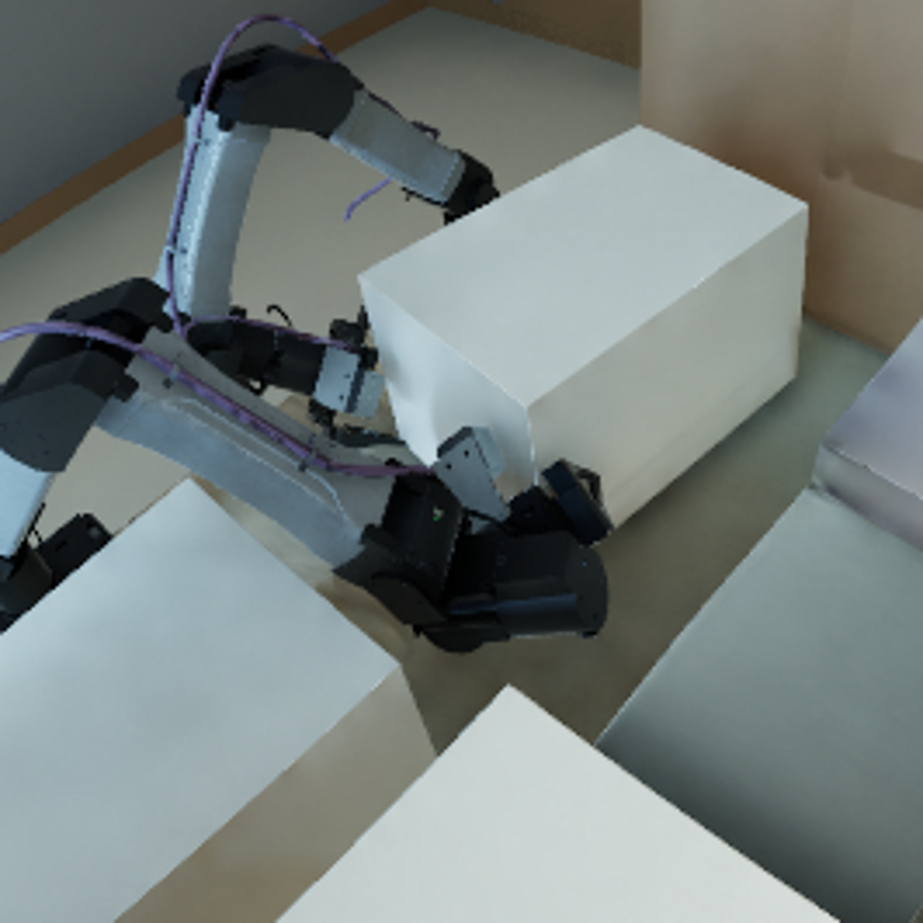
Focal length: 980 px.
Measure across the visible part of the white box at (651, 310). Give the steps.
Actual span ≈ 42.8 cm
Edge pixels: (406, 443), (807, 227)
Apparent span = √((807 - 406)² + (443 - 227)²) = 455 px
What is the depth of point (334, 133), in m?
0.841
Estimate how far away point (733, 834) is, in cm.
50.5
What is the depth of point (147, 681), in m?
0.585
